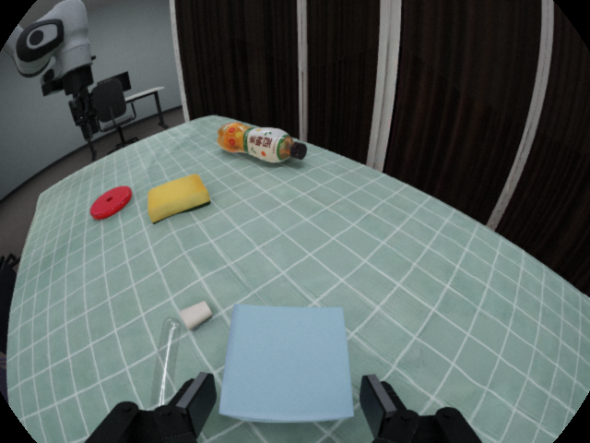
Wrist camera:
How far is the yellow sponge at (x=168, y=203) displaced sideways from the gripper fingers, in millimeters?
I'd say 176 mm left.
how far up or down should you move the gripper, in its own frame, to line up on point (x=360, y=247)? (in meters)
The up/down offset of point (x=360, y=247) from the tool axis, in the gripper's own frame, is 0.08 m up.
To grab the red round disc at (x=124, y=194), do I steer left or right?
Left, judging by the image.
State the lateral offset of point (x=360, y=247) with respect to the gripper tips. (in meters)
Estimate: 0.08 m right.
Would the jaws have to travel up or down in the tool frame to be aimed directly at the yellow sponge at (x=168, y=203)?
It's up in the gripper's frame.
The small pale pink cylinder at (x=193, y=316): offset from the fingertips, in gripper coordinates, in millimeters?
Move the gripper 86 mm left, 18 mm up and 67 mm forward.
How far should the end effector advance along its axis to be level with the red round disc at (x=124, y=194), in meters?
That'd be 0.23 m.
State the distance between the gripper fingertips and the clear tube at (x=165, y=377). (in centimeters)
10 cm in a straight line.
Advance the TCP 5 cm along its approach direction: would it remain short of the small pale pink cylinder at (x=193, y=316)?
yes
